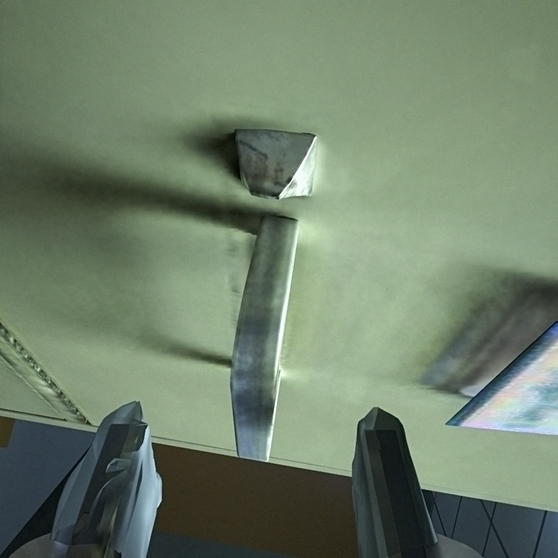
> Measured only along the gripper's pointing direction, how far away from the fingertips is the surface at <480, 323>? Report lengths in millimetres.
~18 mm
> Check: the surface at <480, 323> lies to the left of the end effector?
No
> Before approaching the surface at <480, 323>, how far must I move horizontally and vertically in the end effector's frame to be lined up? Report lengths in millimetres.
55 mm right, then 19 mm up
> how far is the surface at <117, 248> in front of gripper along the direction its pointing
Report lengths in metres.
~0.025 m
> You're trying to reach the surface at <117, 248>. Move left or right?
Left
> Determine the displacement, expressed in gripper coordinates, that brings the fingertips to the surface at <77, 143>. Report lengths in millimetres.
32 mm left, then 68 mm up, then 6 mm forward
